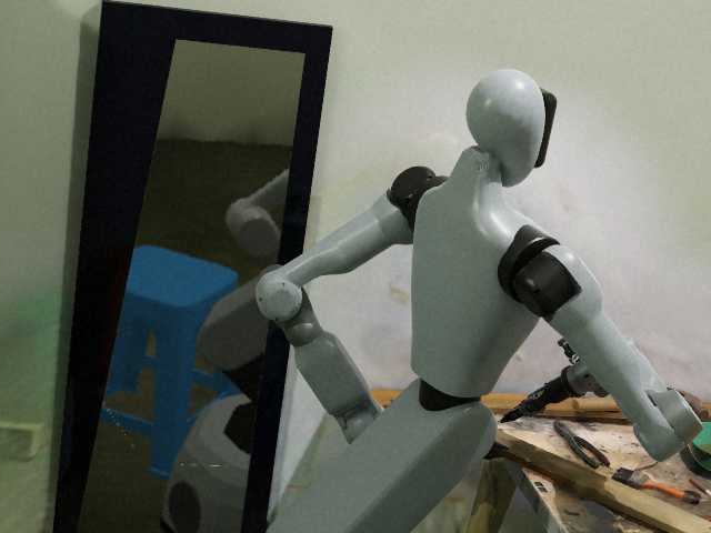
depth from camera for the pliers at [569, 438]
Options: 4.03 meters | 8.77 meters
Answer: 4.03 meters
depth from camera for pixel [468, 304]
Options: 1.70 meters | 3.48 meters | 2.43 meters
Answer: 3.48 meters
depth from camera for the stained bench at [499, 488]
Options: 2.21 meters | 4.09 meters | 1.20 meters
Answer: 4.09 meters
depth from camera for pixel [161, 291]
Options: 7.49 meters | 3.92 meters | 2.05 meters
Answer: 3.92 meters
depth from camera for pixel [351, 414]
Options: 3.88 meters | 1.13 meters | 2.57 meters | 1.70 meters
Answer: 3.88 meters
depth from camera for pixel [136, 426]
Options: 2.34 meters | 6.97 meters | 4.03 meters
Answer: 4.03 meters
